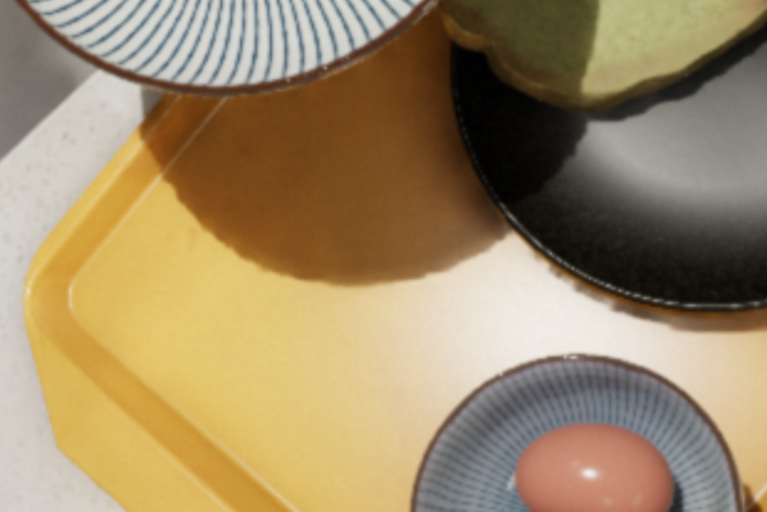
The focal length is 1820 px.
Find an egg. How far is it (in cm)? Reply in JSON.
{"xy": [637, 483], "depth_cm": 63.5}
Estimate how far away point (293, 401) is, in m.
0.72
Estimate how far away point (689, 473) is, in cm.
66.0
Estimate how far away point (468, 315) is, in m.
0.71
